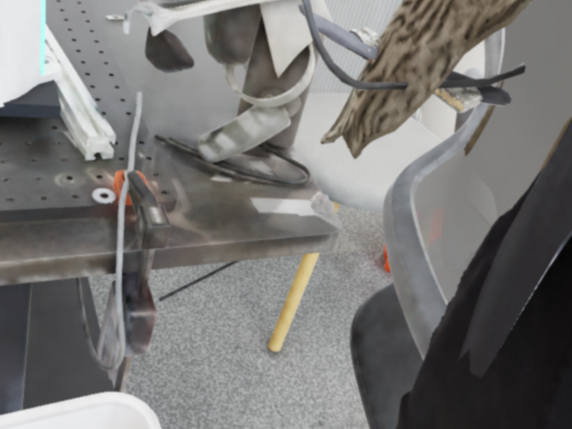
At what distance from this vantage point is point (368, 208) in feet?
4.72

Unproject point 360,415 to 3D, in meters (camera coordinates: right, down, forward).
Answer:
(0.171, 0.461, 1.557)

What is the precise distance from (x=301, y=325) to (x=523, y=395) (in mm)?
1438

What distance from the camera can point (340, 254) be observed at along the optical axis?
2005 mm

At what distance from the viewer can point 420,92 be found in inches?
16.84

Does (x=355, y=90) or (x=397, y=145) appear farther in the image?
(x=397, y=145)

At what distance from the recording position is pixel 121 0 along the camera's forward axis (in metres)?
0.90

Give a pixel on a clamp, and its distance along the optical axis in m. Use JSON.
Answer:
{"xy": [154, 237], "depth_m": 0.507}

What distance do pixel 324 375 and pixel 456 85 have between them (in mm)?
1258

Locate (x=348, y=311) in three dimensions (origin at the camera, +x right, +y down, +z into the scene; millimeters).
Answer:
(169, 261, 1820)

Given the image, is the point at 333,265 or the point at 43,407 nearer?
the point at 43,407

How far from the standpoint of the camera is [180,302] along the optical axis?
166.6 cm

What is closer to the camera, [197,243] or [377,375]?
[197,243]

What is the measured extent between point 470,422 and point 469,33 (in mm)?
216

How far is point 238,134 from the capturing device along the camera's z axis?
0.64 meters

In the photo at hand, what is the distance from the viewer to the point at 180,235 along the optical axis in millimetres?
568

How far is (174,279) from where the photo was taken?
172.1 cm

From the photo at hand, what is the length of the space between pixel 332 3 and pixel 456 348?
56.89 inches
